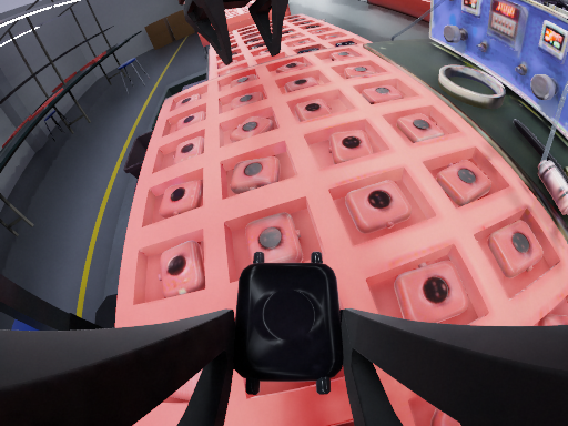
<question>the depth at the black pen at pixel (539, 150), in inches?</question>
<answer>~5.8 inches</answer>
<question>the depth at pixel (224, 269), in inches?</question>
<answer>~6.2 inches</answer>
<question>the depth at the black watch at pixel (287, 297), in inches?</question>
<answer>~3.1 inches</answer>
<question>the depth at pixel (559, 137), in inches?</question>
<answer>~6.2 inches</answer>
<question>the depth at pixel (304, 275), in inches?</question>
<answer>~3.3 inches</answer>
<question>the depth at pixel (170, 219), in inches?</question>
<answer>~7.7 inches</answer>
